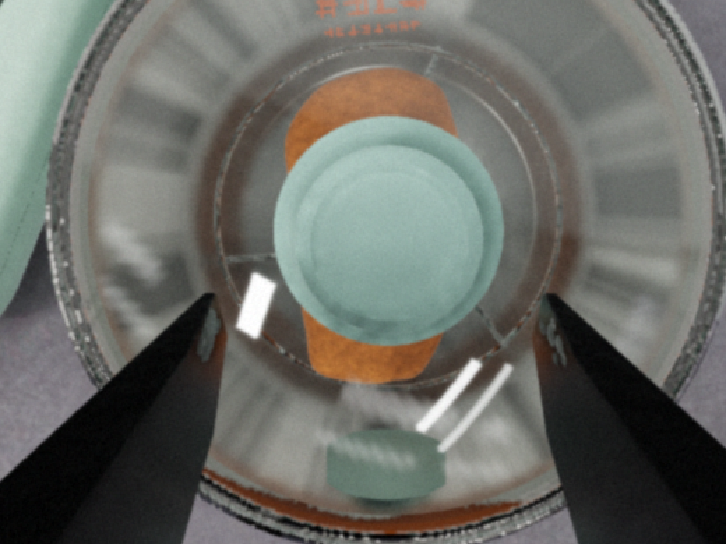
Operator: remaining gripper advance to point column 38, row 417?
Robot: 8 cm
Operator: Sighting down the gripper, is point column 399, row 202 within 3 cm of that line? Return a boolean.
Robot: true
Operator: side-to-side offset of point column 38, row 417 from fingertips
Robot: 15 cm left
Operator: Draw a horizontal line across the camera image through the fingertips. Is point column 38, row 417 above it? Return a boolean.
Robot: false
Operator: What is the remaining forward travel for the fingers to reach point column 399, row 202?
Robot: 1 cm
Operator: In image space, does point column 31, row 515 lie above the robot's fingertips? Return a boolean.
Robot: false
